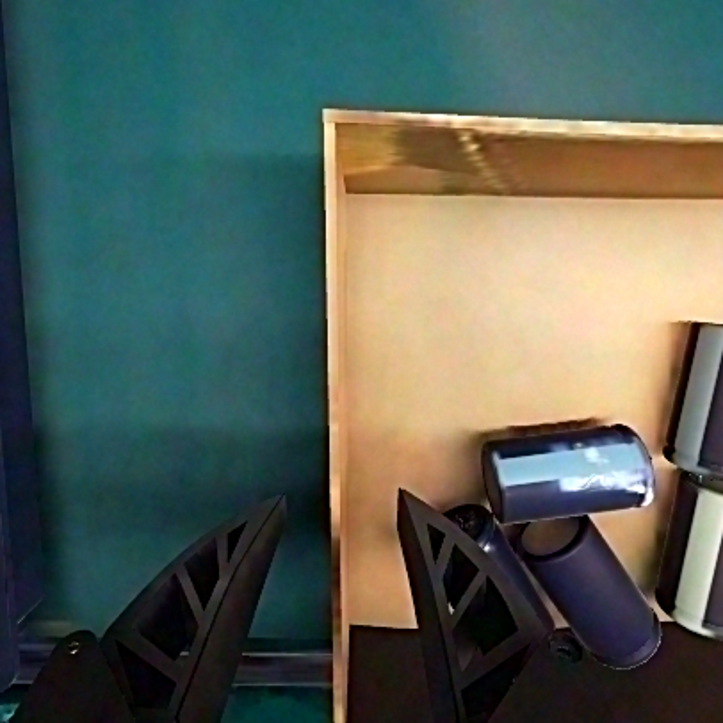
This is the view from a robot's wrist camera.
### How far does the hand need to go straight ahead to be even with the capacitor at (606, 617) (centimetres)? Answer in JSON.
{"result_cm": 2.1}

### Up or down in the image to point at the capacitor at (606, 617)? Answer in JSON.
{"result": "down"}

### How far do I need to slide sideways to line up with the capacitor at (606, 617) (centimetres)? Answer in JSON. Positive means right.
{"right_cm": 10.8}

